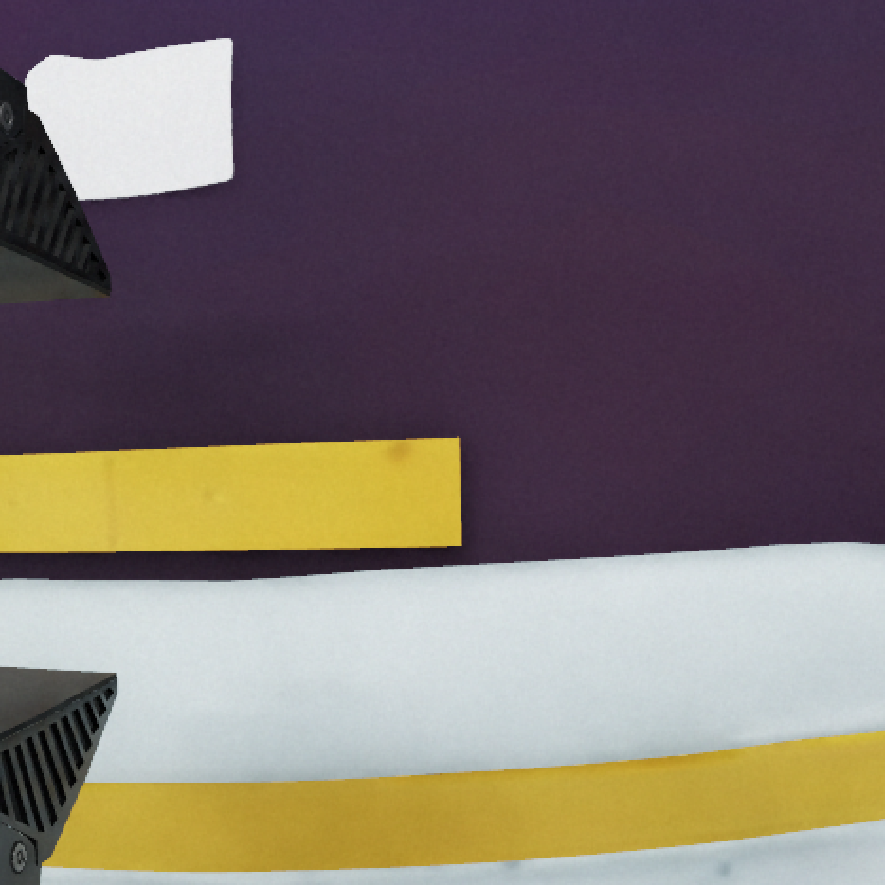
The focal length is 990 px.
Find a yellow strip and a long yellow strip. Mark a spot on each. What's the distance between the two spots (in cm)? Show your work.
Yellow strip: pixel (372, 487), depth ≈ 23.1 cm
Long yellow strip: pixel (556, 813), depth ≈ 22.8 cm
Offset across the image ≈ 9.1 cm
Depth offset = 23.1 − 22.8 = 0.3 cm
Distance = √(offset across the image² + depth offset²) = √(9.1² + 0.3²) = 9.1 cm
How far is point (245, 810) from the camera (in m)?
0.23
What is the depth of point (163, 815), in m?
0.23
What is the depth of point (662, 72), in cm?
23.4
